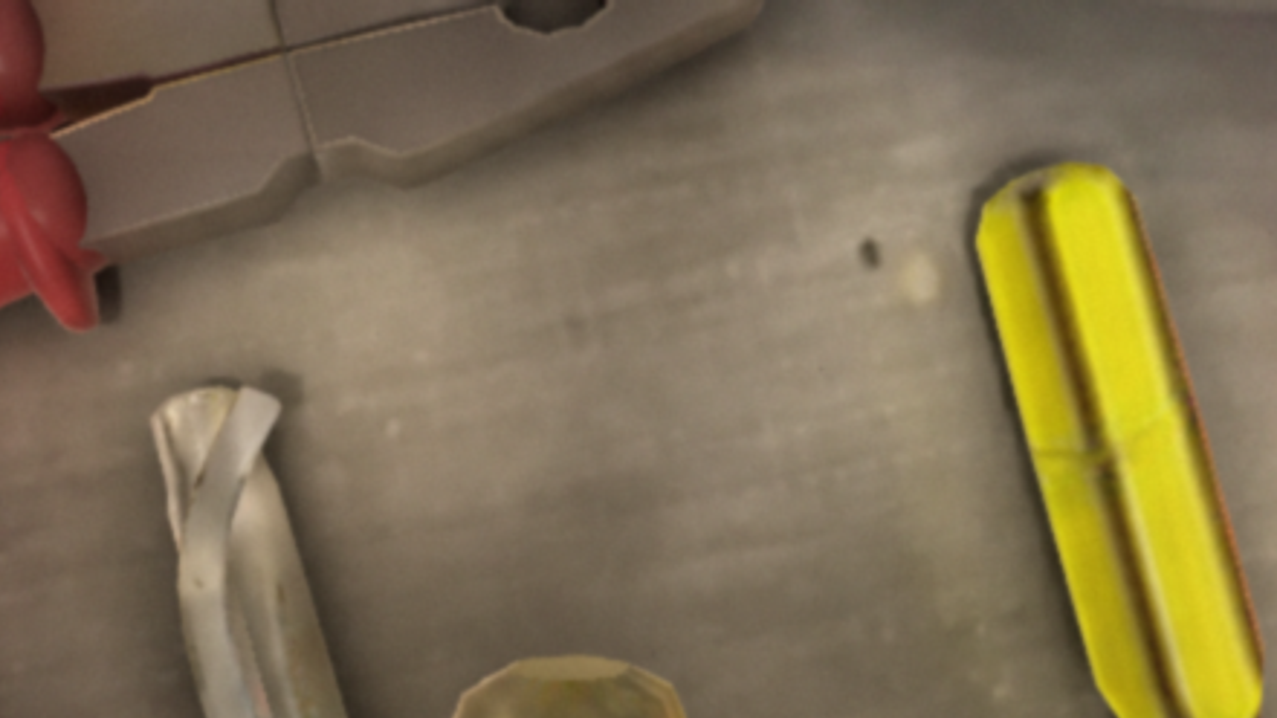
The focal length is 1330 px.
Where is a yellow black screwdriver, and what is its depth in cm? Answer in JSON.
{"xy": [1116, 510], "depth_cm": 14.8}
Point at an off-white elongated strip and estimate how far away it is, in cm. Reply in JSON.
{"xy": [218, 513], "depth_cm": 14.9}
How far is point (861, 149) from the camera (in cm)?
16.9
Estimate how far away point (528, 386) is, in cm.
16.5
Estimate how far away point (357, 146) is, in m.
0.153
